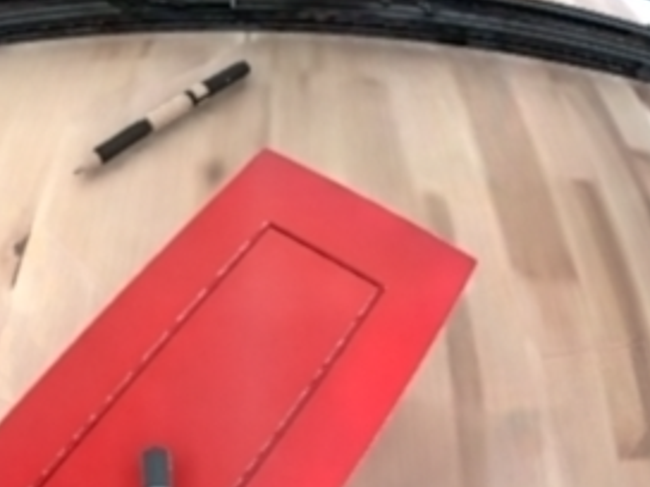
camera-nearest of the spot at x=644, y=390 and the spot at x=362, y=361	spot at x=362, y=361
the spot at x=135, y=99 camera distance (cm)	35.5
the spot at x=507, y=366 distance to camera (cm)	26.6
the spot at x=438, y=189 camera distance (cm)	33.1
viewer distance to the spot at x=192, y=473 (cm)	12.3
